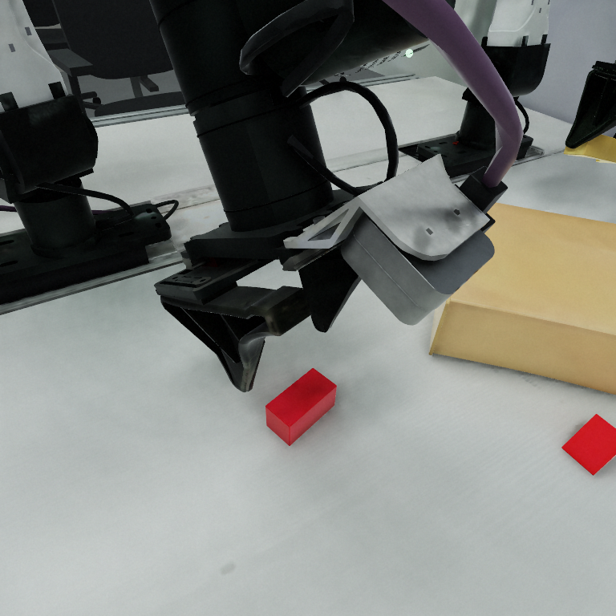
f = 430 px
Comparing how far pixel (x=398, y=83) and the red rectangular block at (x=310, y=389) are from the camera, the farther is pixel (x=398, y=83).
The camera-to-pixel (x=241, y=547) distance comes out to 10.2 in.
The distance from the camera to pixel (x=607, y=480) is 11.7 in.
